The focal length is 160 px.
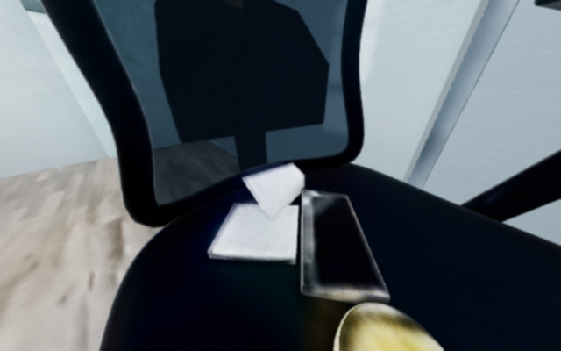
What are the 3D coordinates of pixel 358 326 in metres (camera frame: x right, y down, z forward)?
(0.061, 0.118, 0.128)

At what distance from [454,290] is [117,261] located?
3.337 ft

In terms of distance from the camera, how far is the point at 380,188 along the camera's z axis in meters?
0.333

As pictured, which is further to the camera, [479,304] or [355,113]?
[355,113]

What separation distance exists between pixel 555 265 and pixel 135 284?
0.479m

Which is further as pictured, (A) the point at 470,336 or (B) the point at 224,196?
(B) the point at 224,196

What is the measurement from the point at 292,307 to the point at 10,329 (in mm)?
942

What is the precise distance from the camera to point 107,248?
72.5cm

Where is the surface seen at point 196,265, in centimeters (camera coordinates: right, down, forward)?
(-9.9, 10.6, 19.3)

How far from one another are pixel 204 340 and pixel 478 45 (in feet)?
2.266

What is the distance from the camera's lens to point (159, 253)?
0.677 feet

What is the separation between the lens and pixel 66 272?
0.635 meters

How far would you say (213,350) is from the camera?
5.18 inches

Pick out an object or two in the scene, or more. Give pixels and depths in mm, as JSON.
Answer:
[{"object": "black phone", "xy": [327, 265], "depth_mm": 172}, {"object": "white notebook", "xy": [249, 226], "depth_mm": 229}]

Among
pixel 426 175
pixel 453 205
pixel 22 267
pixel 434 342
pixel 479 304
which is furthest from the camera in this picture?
pixel 22 267

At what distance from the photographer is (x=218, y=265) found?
0.193 meters

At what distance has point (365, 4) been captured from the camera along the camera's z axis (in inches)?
12.10

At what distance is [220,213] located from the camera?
0.881 ft
